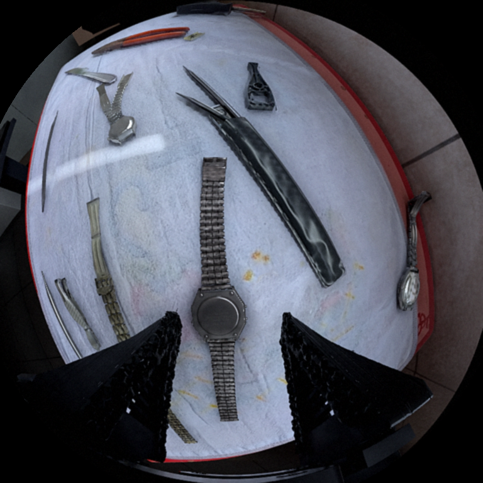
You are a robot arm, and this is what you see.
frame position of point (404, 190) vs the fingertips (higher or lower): higher
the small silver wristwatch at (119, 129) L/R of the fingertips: left
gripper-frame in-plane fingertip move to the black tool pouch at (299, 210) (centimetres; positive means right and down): +5, -5
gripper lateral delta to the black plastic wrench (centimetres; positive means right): +3
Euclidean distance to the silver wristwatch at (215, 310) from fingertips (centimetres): 2
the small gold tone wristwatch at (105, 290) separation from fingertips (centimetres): 9
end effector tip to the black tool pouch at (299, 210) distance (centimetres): 8
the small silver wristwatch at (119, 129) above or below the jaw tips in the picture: above
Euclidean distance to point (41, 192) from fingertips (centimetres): 21
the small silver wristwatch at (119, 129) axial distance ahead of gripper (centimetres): 7
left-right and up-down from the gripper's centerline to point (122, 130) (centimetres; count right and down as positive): -9, -12
